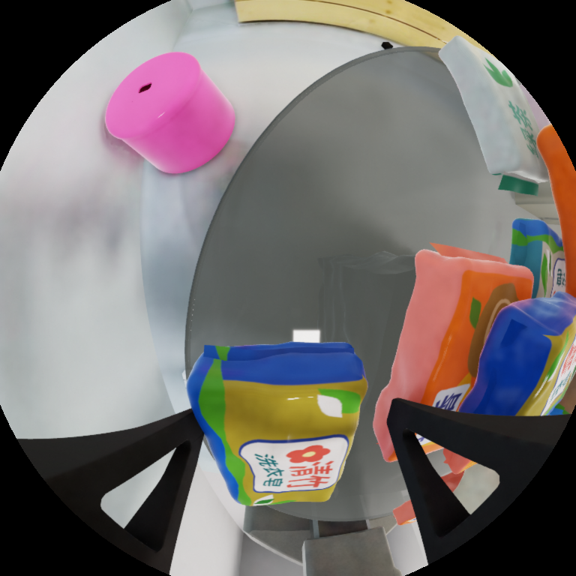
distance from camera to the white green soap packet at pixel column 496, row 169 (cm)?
6.4

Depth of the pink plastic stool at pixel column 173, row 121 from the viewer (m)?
0.257

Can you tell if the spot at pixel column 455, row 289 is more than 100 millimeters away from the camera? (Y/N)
N.

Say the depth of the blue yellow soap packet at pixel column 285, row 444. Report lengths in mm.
66

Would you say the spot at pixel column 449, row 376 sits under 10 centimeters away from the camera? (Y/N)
Y.

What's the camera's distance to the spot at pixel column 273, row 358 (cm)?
7.6

